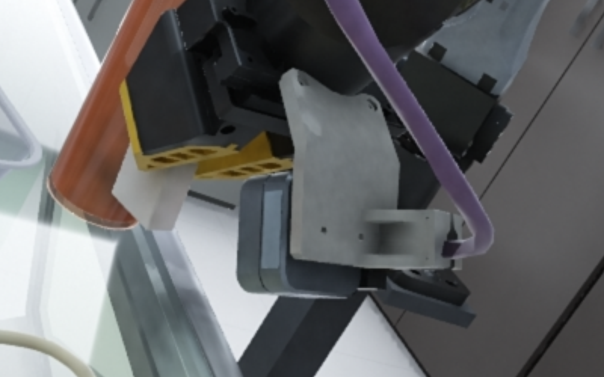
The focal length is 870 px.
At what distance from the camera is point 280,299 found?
70.5 centimetres

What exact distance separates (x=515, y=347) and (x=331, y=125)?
2.036 m

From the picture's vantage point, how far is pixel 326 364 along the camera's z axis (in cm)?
228.1

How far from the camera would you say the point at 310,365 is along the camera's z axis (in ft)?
2.300

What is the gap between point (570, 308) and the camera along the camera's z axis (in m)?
2.143

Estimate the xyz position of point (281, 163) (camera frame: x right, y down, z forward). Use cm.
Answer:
(-0.9, -1.1, 36.5)

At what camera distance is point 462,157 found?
2.084 feet

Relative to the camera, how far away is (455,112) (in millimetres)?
590

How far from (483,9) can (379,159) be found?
0.882ft

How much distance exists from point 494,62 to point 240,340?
1674 mm

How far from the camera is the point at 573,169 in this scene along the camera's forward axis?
2.237 m

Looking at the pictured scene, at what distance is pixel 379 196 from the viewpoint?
1.041 feet

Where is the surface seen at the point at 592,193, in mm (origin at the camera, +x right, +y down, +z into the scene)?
(722, 12, 2167)

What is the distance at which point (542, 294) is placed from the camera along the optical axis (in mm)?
2204

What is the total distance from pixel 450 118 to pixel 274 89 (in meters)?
0.303

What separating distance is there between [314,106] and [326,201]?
3.5cm

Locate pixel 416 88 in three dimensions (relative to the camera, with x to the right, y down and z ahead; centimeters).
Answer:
(7.8, -6.9, 59.6)
